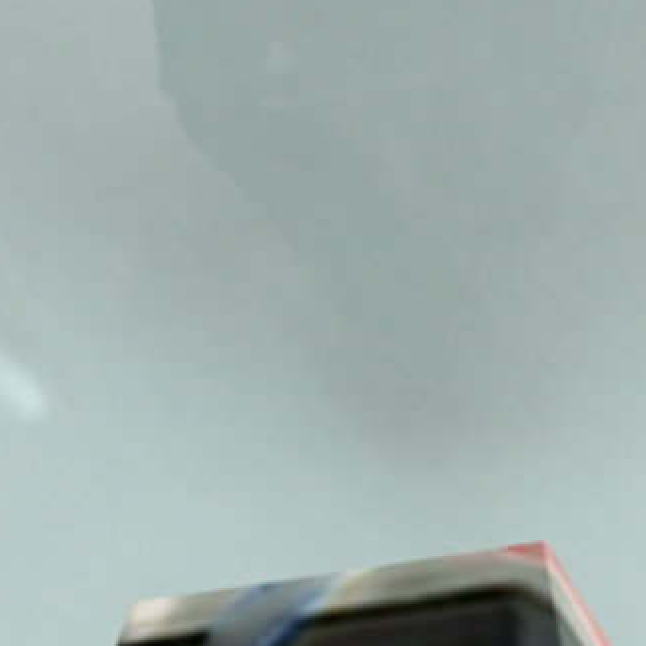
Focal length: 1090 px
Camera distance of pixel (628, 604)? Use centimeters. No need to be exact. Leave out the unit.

17

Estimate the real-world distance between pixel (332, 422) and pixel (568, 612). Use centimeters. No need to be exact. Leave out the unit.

8

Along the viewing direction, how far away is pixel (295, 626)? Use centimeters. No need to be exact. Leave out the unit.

8

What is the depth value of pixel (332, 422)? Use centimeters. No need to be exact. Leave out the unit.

15

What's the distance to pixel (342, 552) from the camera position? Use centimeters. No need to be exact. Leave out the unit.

16

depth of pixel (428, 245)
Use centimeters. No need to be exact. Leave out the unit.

14

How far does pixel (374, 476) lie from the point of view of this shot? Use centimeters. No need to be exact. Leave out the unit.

16

